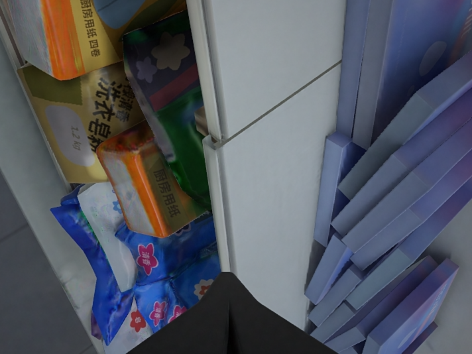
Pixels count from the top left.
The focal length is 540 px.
Input: Lateral offset direction of the blue purple box @ (452, 148) relative to the TCP: left or right?
Output: right
Input: The gripper tips — how far from point (334, 264) (centimetres)? Number only.
Output: 40.9
Input: What left-right shift would put the TCP in line with point (425, 113) (centimetres)? Number only. Use signs: + is right.
Output: 14.6
Input: Is 20 cm more than the distance from the fingertips to point (424, 126)?
Output: no
